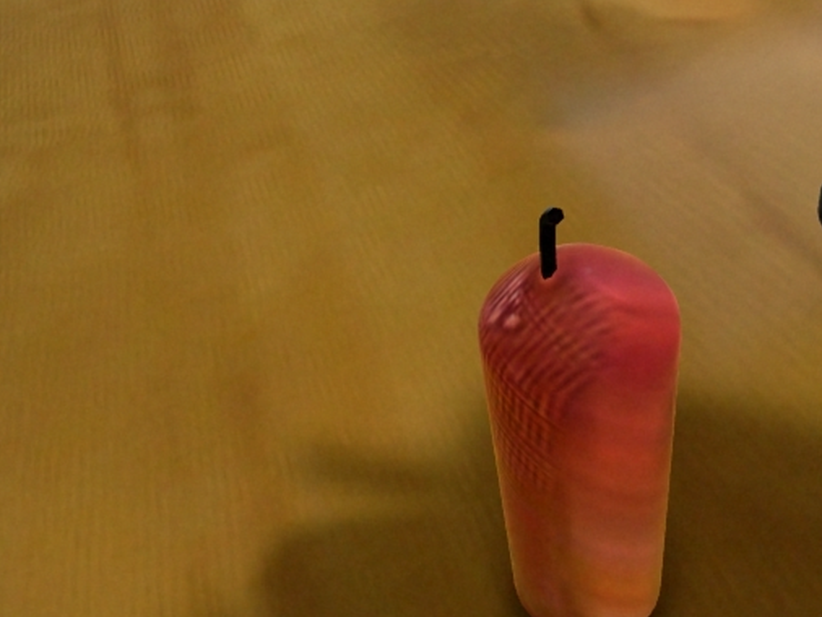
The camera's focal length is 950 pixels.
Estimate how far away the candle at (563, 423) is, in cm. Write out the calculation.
True span ≈ 2.5 cm
Edge pixels: (489, 417), (674, 433)
Span in pixels = √((674 - 489)² + (433 - 417)²) = 186 px
Depth = focal length · true span / span in pixels = 950 · 2.5 / 186 = 12.8 cm
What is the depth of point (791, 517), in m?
0.175
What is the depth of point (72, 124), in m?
0.319
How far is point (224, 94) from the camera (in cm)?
30.9
